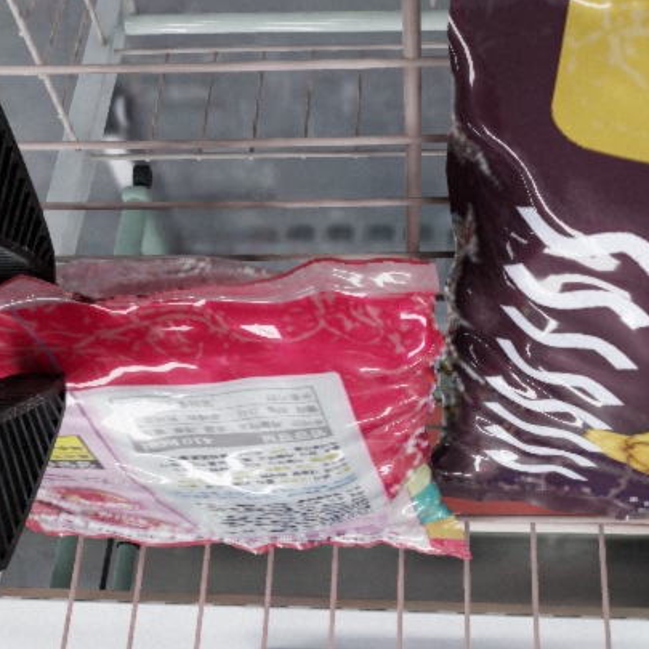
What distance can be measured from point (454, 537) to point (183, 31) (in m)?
0.34

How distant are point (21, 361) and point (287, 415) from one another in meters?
0.06

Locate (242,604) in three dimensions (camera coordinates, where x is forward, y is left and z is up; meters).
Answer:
(1.027, 0.090, -0.308)

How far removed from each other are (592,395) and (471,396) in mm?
46

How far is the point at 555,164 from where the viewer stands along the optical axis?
0.19m

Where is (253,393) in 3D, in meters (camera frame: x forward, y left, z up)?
(0.200, 0.015, -0.015)

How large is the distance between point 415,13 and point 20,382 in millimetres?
108

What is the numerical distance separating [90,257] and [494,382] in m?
0.12

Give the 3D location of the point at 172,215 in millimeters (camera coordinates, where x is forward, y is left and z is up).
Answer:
(1685, 263, 187)

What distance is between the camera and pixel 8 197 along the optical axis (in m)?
0.17

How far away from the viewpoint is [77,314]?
0.614ft

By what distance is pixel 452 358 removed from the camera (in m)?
0.28

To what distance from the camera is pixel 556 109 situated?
18.2cm

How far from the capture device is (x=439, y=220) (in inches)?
64.58

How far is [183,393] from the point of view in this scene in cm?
19.8

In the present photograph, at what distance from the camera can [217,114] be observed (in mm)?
1462

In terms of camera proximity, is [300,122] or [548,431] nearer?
[548,431]

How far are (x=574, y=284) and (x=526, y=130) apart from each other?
0.04m

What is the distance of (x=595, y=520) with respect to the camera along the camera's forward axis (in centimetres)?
36.4
